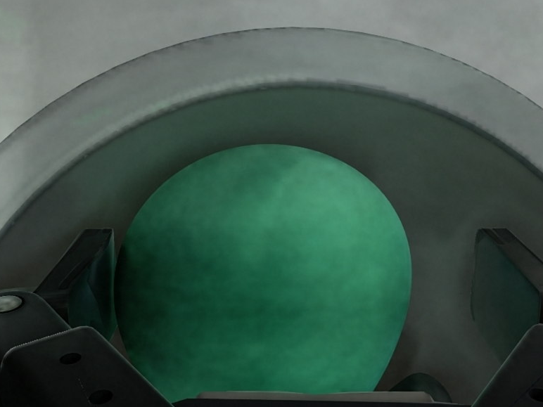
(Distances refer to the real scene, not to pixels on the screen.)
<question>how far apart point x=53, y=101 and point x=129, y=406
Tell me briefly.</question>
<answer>I get 7.5 cm.</answer>
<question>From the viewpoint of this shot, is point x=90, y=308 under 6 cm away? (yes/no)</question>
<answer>no</answer>
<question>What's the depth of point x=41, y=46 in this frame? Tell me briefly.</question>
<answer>12.7 cm.</answer>
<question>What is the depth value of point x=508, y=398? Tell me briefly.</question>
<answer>Roughly 6.9 cm.</answer>
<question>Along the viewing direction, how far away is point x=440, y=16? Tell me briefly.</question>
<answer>Somewhere near 13.6 cm.</answer>
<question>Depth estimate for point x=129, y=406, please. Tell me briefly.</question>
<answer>6.8 cm or so.</answer>
